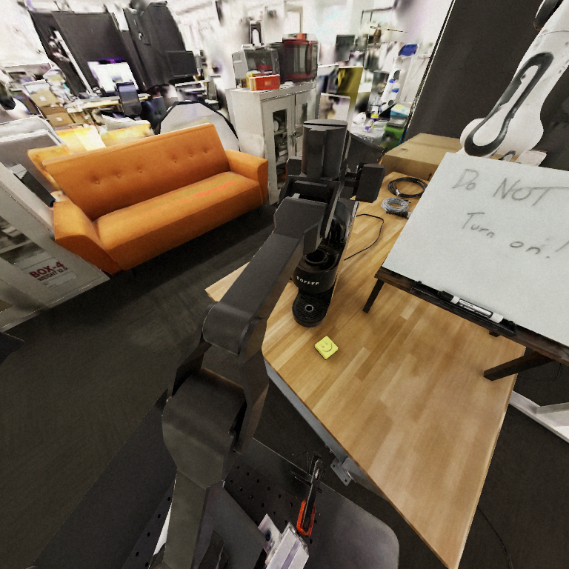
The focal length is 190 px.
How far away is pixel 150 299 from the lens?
66.08 inches

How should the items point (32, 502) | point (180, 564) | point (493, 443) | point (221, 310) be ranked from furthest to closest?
1. point (32, 502)
2. point (493, 443)
3. point (180, 564)
4. point (221, 310)

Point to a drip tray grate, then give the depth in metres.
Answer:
(297, 303), 0.683 metres

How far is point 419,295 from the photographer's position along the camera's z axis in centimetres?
48.3

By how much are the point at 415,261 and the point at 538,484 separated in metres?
1.376

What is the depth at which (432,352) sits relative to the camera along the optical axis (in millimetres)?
590

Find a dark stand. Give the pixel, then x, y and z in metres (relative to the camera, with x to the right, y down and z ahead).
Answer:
[556,349], at (0.548, 0.131, 0.392)

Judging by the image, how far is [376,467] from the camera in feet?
1.425

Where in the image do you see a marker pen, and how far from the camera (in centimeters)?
[467, 306], 44.4 centimeters

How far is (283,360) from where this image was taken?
1.935 ft

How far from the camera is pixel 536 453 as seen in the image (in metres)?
0.977

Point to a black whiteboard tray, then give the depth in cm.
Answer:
(422,290), 49.1 cm

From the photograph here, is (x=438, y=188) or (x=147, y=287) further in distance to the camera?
(x=147, y=287)

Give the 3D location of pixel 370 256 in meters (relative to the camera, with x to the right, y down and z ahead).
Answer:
(0.384, -0.124, 0.863)

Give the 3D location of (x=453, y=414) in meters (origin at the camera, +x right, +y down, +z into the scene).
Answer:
(0.428, 0.328, 0.490)

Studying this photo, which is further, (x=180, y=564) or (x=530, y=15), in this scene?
(x=530, y=15)

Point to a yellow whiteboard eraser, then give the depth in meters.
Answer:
(327, 350), 0.582 meters

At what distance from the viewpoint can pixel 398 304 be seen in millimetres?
702

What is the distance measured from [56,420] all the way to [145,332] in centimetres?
61.8

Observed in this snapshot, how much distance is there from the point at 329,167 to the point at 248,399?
28.7cm

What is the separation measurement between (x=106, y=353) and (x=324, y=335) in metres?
1.624

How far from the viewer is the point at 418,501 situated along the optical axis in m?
0.399
